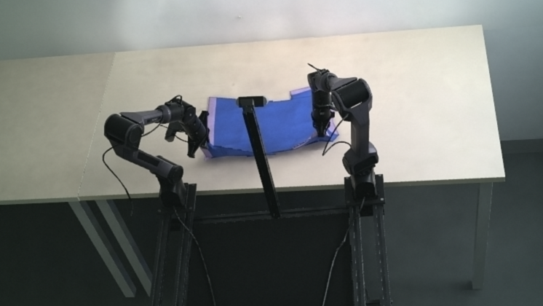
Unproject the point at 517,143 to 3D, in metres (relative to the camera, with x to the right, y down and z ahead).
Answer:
(1.047, -0.042, 3.394)

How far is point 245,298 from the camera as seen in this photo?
2.349m

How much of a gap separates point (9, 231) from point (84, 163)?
104.0 cm

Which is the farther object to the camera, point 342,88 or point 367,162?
point 367,162

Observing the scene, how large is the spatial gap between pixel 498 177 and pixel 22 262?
2109 millimetres

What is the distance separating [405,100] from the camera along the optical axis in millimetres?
2733

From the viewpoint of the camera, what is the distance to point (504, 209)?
3276 mm

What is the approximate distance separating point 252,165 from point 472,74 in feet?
2.717

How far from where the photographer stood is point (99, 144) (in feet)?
9.294

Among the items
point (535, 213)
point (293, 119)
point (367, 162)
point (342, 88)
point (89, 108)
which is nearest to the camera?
point (342, 88)

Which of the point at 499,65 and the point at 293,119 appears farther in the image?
the point at 499,65

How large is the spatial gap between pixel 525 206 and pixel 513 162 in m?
0.231

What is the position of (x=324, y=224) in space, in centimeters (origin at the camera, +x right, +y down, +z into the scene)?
(16.6, 22.0, 247.0)

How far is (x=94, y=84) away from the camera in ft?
9.954

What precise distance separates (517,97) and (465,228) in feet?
1.855

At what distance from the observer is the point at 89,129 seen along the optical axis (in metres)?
2.887

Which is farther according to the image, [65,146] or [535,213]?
[535,213]

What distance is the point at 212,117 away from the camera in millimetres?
2821

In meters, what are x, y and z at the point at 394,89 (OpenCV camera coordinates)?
(0.427, -0.222, 2.776)

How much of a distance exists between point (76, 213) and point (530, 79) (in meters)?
1.800

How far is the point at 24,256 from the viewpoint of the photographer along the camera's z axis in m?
3.518

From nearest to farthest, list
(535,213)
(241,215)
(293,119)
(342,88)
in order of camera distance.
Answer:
(342,88) < (241,215) < (293,119) < (535,213)

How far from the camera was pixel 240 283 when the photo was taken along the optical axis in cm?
238.4
